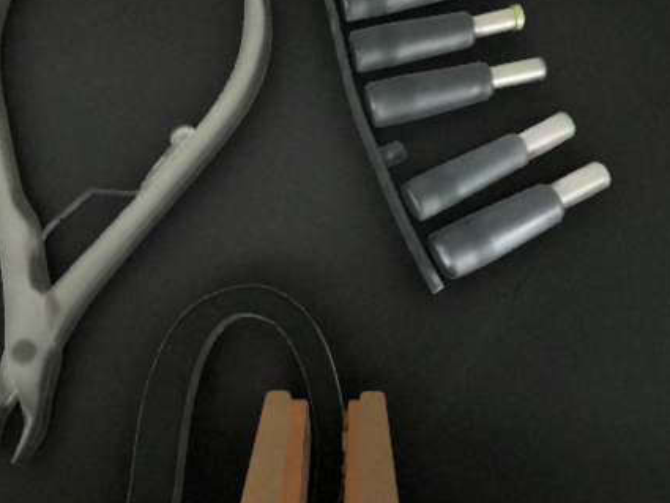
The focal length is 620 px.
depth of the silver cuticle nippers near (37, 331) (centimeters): 13.0
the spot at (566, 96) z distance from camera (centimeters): 14.2
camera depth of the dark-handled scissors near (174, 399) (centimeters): 11.2
